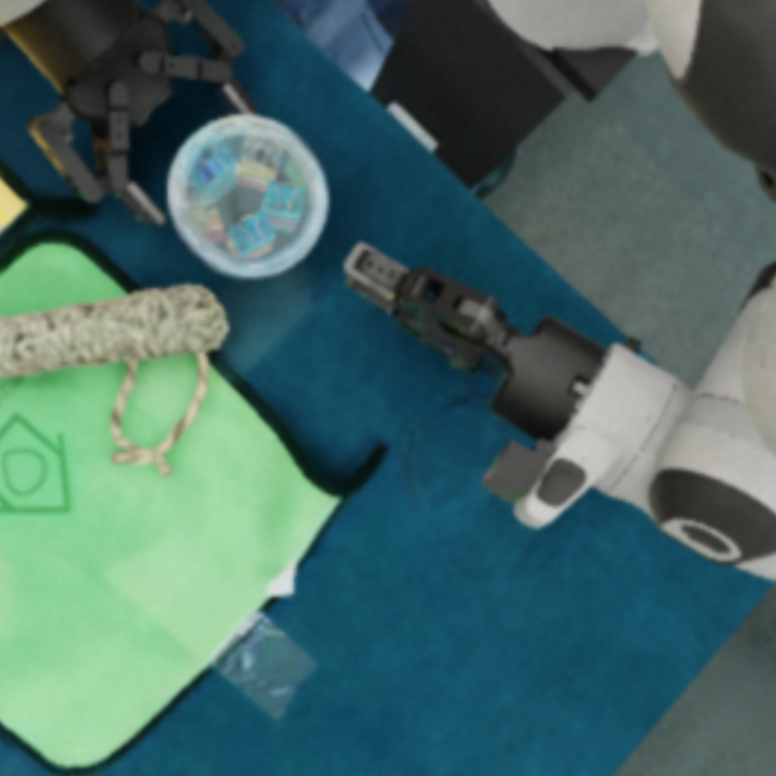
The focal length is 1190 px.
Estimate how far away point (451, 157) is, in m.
1.160
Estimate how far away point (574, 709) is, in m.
0.909
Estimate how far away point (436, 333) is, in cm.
75.8
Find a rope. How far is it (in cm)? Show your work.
Position in the image: (154, 333)
Opposite edges: (18, 314), (205, 394)
Size in pixels = sqrt((205 - 18)^2 + (394 - 314)^2) = 203 px
Physical size ≈ 13.5 cm
Distance from the camera = focal length * physical size / size in pixels = 1190 * 13.5 / 203 = 79.1 cm
